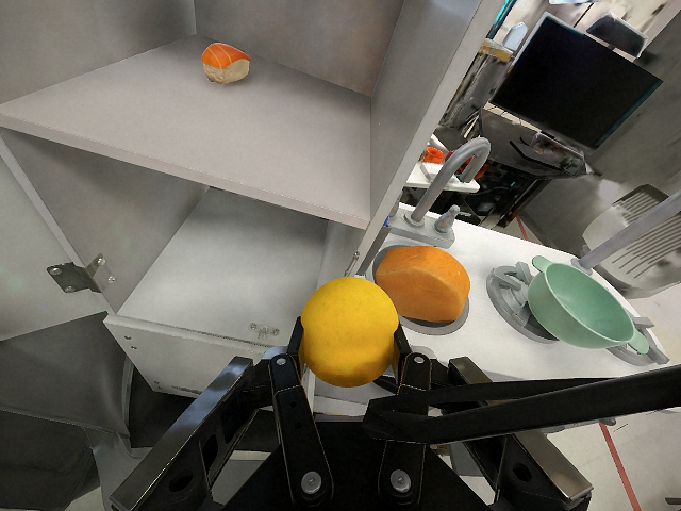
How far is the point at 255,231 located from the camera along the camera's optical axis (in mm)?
482

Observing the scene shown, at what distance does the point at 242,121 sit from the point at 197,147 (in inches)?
2.32

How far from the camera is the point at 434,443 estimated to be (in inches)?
2.14

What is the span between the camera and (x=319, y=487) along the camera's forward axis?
0.246 feet

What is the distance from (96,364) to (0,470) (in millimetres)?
481

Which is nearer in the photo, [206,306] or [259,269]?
[206,306]

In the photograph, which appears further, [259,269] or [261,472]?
[259,269]

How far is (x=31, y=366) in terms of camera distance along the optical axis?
30.4 centimetres

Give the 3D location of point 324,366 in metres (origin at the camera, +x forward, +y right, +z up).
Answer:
(0.146, -0.009, -0.060)

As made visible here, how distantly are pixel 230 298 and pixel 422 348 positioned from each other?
315 millimetres

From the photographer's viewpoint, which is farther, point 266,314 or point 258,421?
point 258,421

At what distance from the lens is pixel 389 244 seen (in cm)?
42.7

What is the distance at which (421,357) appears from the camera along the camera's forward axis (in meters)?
0.129

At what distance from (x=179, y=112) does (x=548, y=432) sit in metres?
0.633

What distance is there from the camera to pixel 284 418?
0.311 feet

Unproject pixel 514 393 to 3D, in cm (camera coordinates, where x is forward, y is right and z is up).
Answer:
(7.1, 4.6, -3.6)

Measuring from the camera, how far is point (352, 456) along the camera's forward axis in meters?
0.089
